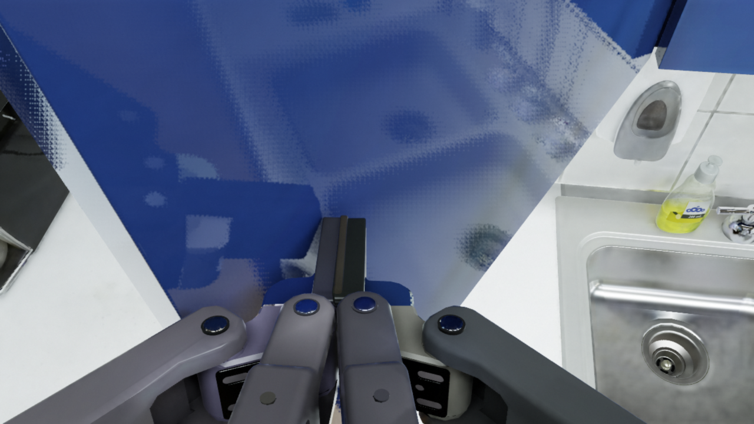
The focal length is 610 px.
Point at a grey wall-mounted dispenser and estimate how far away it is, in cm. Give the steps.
Pixel: (648, 111)
Opposite edges: (626, 110), (675, 133)
Size in the image = √((675 − 626)² + (133 − 110)²) = 54 px
Actual size ≈ 8.1 cm
Distance from the camera = focal length × actual size ÷ size in the image = 610 × 8.1 ÷ 54 = 91.5 cm
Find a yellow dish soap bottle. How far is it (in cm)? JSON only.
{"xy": [691, 203], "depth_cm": 101.1}
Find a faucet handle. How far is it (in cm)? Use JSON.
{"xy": [748, 217], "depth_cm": 103.5}
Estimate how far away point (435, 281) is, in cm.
30.2
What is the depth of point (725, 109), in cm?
97.5
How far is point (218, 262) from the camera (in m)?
0.143
